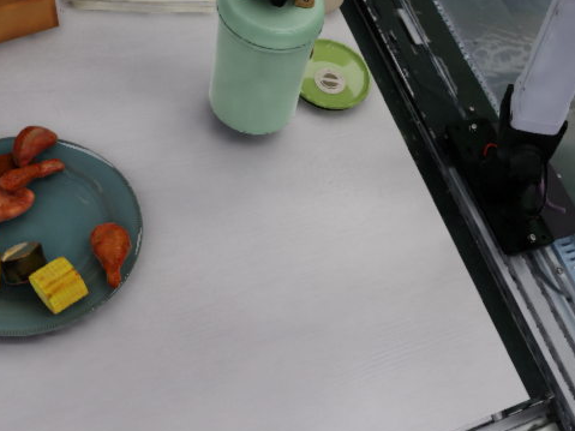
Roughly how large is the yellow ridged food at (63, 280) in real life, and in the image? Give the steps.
Physical size ≈ 4.3 cm
Edge pixels: (39, 296), (77, 272)
Size in the image = √((77 − 39)² + (296 − 272)²) = 45 px
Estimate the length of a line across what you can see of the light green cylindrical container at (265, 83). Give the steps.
Physical size ≈ 10.1 cm
Edge pixels: (212, 70), (299, 92)
Size in the image = √((299 − 212)² + (92 − 70)²) = 90 px
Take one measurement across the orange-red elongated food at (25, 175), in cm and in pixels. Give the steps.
Physical size ≈ 6.9 cm
Edge pixels: (0, 188), (59, 159)
Size in the image = √((59 − 0)² + (188 − 159)²) = 66 px
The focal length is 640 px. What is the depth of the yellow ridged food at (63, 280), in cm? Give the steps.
Depth = focal length × physical size ÷ size in the image = 640 × 4.3 ÷ 45 = 61.2 cm
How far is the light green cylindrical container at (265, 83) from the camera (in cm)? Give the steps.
Depth = focal length × physical size ÷ size in the image = 640 × 10.1 ÷ 90 = 71.8 cm
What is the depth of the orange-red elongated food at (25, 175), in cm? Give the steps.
Depth = focal length × physical size ÷ size in the image = 640 × 6.9 ÷ 66 = 66.9 cm
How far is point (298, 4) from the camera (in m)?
0.64
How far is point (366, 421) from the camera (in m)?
0.67
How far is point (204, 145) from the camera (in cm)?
77.1
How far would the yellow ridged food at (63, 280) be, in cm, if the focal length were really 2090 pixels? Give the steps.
Depth = focal length × physical size ÷ size in the image = 2090 × 4.3 ÷ 45 = 199.7 cm
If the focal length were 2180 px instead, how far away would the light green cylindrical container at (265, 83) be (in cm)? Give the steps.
Depth = focal length × physical size ÷ size in the image = 2180 × 10.1 ÷ 90 = 244.6 cm
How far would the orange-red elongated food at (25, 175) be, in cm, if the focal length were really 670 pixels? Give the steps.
Depth = focal length × physical size ÷ size in the image = 670 × 6.9 ÷ 66 = 70.0 cm
